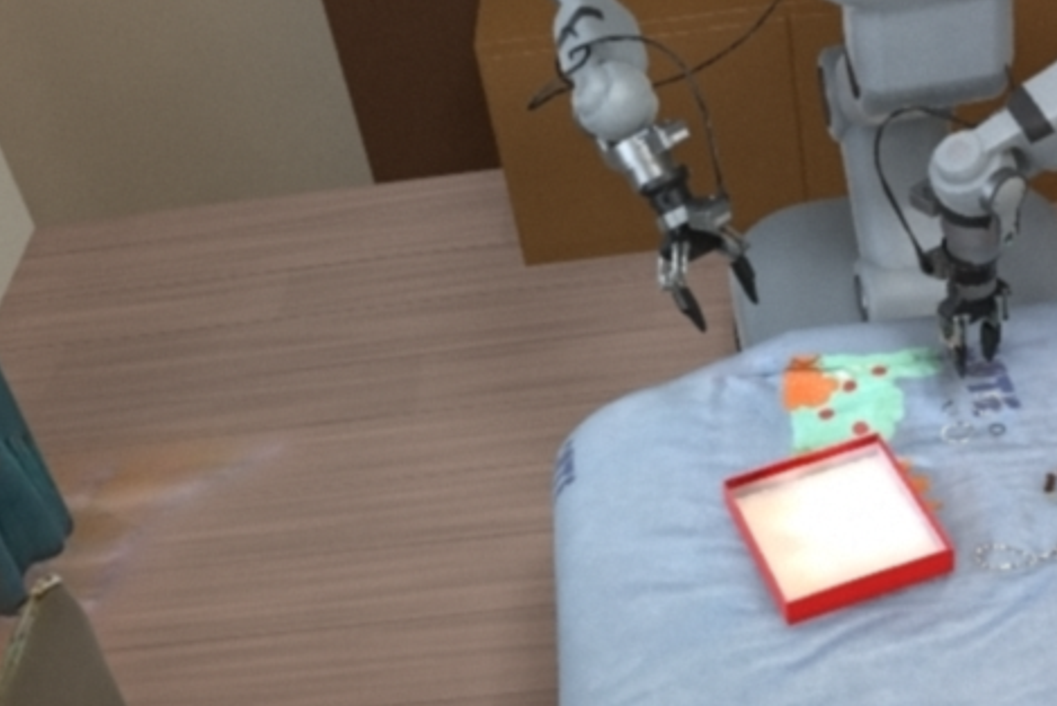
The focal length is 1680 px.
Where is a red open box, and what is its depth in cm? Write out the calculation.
Location: (832, 533)
Endpoints: (752, 554), (920, 498)
Size in pixels = sqrt((920 - 752)**2 + (554 - 498)**2) = 177 px
Actual size ~ 21.1 cm
Depth = focal length * actual size / size in pixels = 1680 * 21.1 / 177 = 200.3 cm
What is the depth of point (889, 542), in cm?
196.0
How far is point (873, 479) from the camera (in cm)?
204.3
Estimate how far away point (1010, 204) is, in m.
1.86
